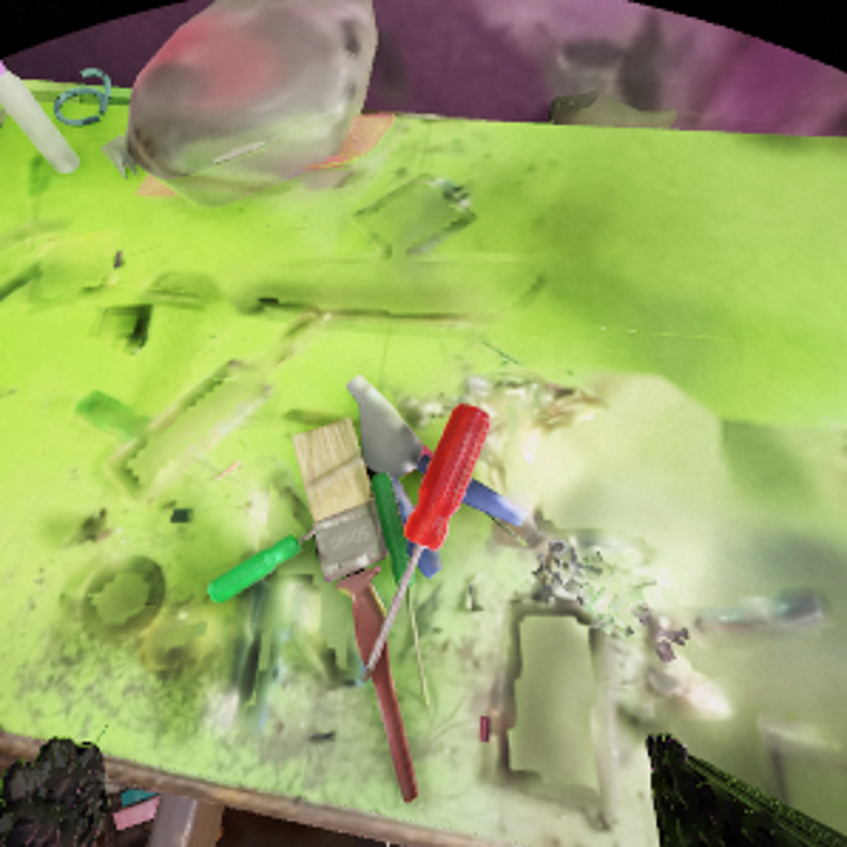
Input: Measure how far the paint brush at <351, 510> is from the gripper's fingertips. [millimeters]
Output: 280 mm
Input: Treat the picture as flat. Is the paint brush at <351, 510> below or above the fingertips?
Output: Above
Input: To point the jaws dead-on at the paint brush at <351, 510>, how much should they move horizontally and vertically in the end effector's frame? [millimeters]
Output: 33 mm left and 36 mm down
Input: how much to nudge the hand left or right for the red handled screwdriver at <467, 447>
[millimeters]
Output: 53 mm right
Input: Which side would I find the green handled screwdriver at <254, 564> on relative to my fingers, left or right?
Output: Left
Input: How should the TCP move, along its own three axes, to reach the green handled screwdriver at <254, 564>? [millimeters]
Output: 104 mm left, 73 mm down and 266 mm forward
